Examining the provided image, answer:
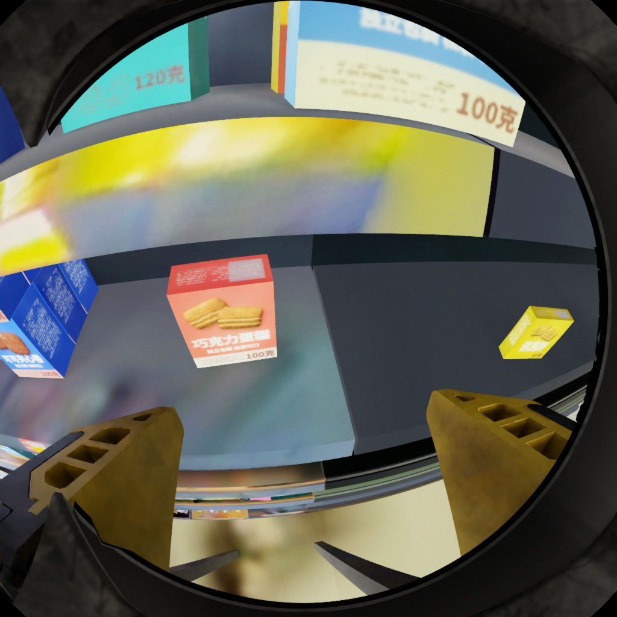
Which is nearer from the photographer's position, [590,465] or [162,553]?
[590,465]

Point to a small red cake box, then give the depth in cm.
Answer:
[234, 292], 22.7 cm

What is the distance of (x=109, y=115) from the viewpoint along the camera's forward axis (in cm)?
9.6

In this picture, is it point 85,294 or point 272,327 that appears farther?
point 85,294

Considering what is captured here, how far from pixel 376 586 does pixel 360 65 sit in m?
0.491

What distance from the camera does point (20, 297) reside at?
19.2cm

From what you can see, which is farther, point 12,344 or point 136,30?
point 12,344

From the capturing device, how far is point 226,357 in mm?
288

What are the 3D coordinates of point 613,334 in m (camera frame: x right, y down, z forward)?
(0.016, 0.001, 0.009)

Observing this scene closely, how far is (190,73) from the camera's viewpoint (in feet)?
0.308

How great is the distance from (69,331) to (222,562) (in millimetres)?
1034

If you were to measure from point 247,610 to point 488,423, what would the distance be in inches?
3.02

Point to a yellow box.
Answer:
[546, 323]

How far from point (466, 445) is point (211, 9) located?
99 millimetres

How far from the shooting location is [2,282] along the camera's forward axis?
0.537 feet

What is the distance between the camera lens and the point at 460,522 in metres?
0.067

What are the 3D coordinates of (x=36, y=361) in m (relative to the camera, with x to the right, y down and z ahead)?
(-0.319, 0.062, 0.227)

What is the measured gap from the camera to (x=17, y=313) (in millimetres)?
186

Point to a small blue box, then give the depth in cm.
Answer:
[75,314], 29.7 cm

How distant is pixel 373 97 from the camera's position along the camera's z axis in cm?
6.8
